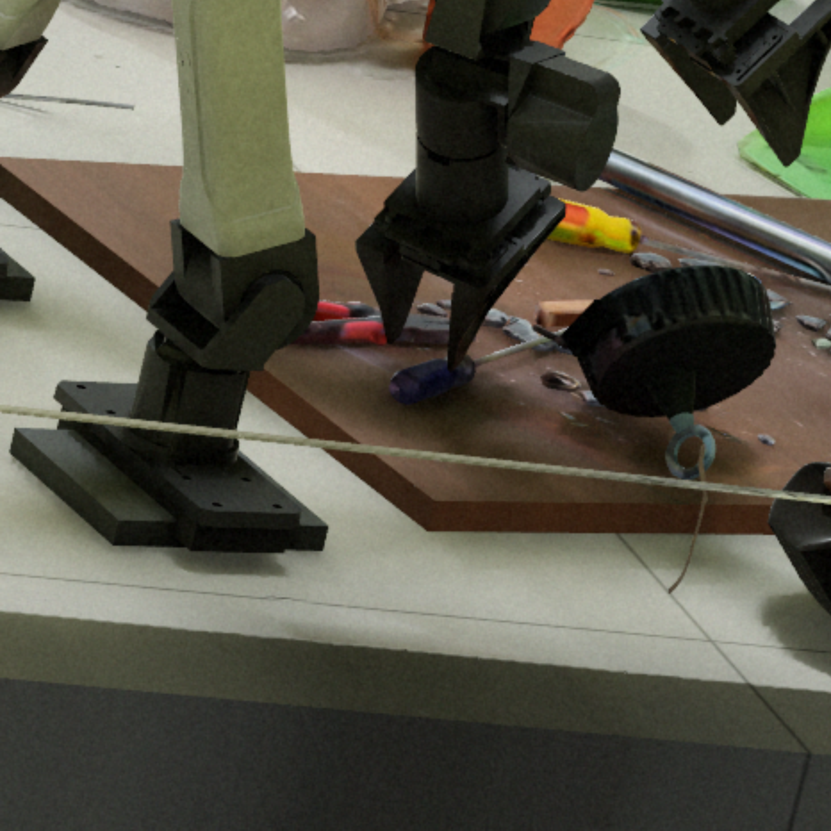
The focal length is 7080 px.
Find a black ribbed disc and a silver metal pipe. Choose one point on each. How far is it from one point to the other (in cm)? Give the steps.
Black ribbed disc: at (674, 373), depth ≈ 440.6 cm
Silver metal pipe: at (687, 198), depth ≈ 492.8 cm
Offset in the image plane ≈ 11.8 cm
Depth offset = 492.8 − 440.6 = 52.2 cm
Distance = √(offset in the image plane² + depth offset²) = √(11.8² + 52.2²) = 53.5 cm
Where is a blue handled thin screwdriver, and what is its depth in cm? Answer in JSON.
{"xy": [421, 384], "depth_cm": 439.2}
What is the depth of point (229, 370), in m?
4.12
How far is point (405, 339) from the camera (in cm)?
450.4
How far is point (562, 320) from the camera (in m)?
4.63
